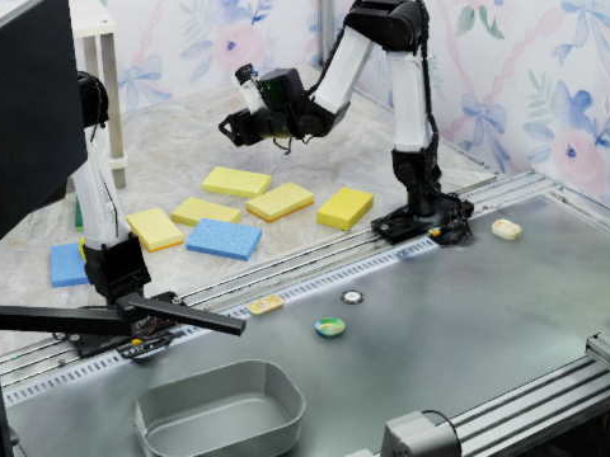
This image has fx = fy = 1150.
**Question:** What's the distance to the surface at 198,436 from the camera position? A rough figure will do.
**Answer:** 1.7 m

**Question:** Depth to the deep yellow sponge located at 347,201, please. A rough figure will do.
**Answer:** 2.2 m

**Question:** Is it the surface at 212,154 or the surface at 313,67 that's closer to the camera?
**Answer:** the surface at 212,154

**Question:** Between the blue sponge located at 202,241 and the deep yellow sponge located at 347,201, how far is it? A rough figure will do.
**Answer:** 0.3 m

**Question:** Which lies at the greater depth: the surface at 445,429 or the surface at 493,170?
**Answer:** the surface at 493,170

